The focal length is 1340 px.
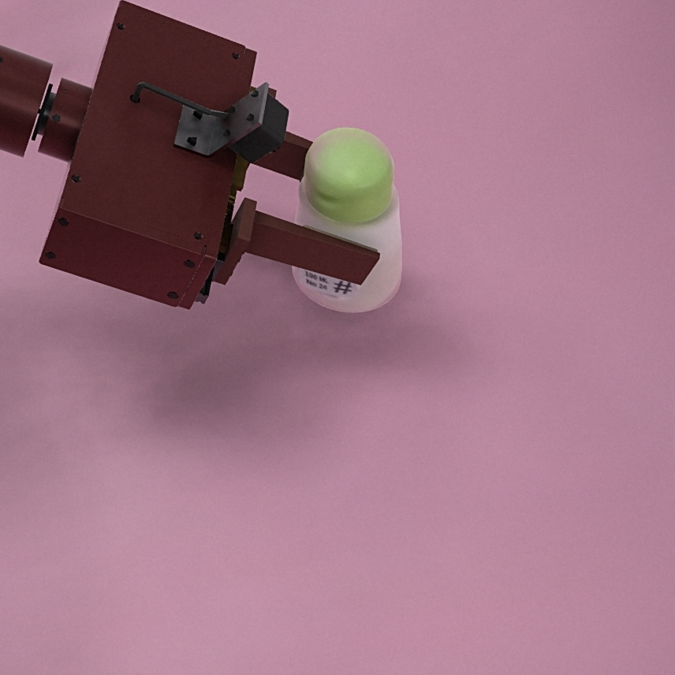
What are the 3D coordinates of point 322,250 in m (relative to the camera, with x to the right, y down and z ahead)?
(-0.007, -0.042, 0.649)

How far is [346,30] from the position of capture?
85.9cm

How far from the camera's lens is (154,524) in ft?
2.10

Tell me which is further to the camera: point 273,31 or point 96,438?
point 273,31

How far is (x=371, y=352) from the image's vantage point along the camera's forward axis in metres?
0.70

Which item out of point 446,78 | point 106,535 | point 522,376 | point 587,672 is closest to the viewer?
point 587,672

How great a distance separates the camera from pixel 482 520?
2.107ft

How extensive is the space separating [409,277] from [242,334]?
0.10m

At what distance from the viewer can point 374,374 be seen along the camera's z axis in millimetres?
694

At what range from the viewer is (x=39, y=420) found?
674 millimetres

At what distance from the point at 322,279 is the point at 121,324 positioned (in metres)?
0.12

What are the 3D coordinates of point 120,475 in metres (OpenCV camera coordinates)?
(-0.106, 0.067, 0.655)

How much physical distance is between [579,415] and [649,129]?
8.50 inches

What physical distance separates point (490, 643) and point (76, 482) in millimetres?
213

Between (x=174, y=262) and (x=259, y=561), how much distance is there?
145 millimetres

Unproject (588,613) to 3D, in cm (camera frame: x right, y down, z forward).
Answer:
(11.4, 12.6, 61.3)

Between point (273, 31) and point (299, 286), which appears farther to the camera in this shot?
point (273, 31)

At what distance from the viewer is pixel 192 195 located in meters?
0.61

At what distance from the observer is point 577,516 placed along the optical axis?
2.113 ft

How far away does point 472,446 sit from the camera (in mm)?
668

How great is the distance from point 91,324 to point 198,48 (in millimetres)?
156

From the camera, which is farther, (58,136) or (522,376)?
(522,376)

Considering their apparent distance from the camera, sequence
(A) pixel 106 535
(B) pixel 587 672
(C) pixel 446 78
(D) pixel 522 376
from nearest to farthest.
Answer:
(B) pixel 587 672 < (A) pixel 106 535 < (D) pixel 522 376 < (C) pixel 446 78
